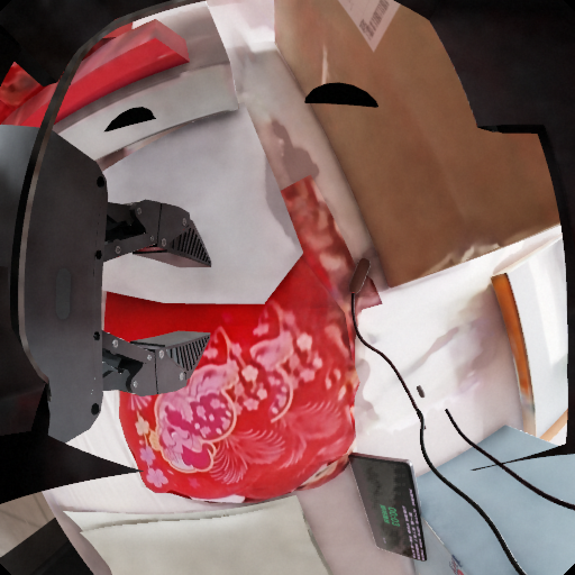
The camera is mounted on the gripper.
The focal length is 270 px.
gripper approach distance point column 374, row 209 - 37mm
gripper-frame offset to the black cables at pixel column 356, row 281 - Right by 129mm; up by 17mm; forward by 51mm
hand lateral shift for the black smartphone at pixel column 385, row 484 - Right by 159mm
point column 374, row 209 left-right offset from the jaws - Right by 145mm
the black smartphone approach depth from fingertips - 15mm
